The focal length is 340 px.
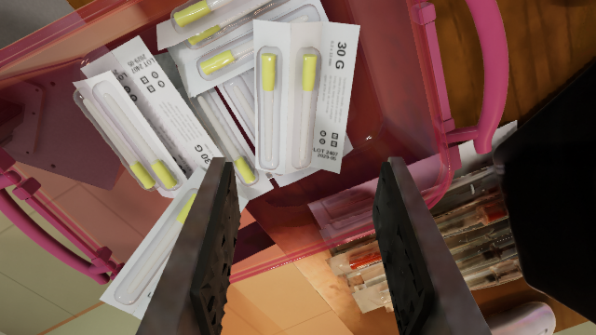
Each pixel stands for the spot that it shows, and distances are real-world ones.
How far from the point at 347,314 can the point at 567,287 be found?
17.7 cm

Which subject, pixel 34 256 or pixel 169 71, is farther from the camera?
pixel 34 256

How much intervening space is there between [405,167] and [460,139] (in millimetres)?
66

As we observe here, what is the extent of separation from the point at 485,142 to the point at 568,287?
152mm

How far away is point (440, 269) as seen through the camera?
0.230 feet

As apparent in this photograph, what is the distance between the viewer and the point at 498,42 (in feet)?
0.391

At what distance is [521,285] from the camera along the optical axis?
1.068 ft

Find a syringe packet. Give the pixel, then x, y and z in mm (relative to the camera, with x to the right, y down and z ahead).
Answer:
[483, 208], at (127, 28, 231)

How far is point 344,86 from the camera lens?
175 millimetres

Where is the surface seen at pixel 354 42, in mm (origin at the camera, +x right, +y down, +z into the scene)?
(27, -60, 163)

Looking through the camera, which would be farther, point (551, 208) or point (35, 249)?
point (35, 249)

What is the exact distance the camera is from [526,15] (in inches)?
7.52

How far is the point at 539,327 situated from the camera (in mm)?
324

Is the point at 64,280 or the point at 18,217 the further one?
the point at 64,280

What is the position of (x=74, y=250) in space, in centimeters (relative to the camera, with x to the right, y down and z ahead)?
(-93.7, 35.0, 142.4)

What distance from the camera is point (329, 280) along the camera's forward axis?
298mm

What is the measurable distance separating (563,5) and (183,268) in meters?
0.238

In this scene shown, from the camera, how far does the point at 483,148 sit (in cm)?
14.7
